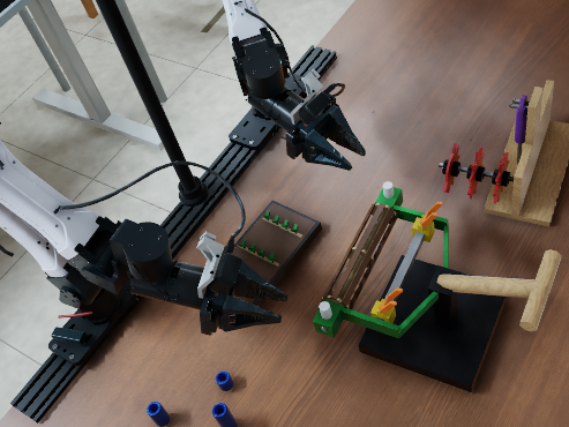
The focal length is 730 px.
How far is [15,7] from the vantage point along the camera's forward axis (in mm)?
1933

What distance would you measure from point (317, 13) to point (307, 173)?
1.682 m

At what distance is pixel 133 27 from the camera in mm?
2446

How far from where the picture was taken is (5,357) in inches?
84.39

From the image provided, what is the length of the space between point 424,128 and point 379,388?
515 millimetres

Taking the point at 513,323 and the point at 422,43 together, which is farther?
the point at 422,43

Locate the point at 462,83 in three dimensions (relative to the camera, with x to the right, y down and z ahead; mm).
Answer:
(340, -249, 1396)

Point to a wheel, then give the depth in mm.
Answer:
[450, 171], 1173 mm

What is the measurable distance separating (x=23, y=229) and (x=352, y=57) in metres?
0.772

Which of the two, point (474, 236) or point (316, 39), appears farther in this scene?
point (316, 39)

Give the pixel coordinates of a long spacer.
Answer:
(219,410)

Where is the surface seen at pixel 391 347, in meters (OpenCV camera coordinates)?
(0.155, 0.194, 1.060)

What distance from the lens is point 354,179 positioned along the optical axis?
130.2 centimetres

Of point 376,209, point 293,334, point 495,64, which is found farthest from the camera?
point 495,64

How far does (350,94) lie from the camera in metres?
1.439

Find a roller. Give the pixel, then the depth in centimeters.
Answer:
[357,270], 101.3 centimeters

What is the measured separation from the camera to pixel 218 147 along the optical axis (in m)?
2.503

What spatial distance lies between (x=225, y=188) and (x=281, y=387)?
40.4cm

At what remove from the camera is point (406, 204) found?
4.081 ft

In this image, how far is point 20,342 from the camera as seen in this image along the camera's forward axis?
216.6 cm
